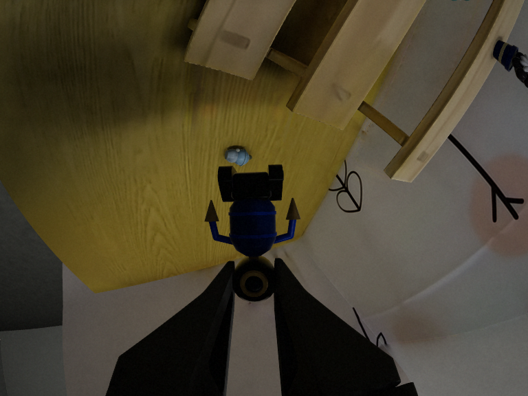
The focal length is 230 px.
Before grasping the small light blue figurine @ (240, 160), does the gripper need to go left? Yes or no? yes
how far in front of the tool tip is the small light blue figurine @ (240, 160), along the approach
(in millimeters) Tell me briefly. Close to 189 millimetres.
